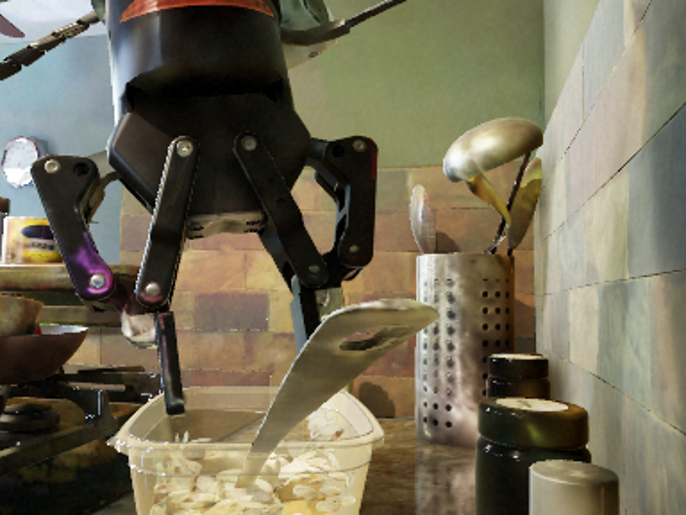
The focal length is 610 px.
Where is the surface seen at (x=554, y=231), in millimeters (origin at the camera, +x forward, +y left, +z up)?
(486, -169, 21)

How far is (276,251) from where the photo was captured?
25.3cm

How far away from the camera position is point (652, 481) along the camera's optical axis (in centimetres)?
21.7

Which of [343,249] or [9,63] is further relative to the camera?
[9,63]

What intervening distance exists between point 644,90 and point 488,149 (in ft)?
0.844

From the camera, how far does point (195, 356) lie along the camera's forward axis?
746 mm

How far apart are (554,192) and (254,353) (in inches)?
15.97

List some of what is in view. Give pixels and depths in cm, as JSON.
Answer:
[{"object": "ladle", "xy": [476, 154], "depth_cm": 48.8}, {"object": "frying pan", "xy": [9, 358], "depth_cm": 48.7}, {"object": "spoon", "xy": [424, 213], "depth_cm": 63.1}]

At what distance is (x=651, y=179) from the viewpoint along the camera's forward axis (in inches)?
8.60

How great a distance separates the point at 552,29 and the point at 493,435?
504 millimetres

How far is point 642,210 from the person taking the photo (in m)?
0.231

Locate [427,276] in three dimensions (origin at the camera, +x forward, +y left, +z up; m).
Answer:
(0.588, -0.082, -0.018)

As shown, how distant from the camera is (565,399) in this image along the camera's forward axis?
43.0 cm

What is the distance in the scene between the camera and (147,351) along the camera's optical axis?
76.2 cm

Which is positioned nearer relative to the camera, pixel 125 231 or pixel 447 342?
pixel 447 342

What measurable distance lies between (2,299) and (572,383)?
1.403 feet

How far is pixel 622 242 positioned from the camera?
263mm

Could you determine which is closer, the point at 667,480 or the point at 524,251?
the point at 667,480
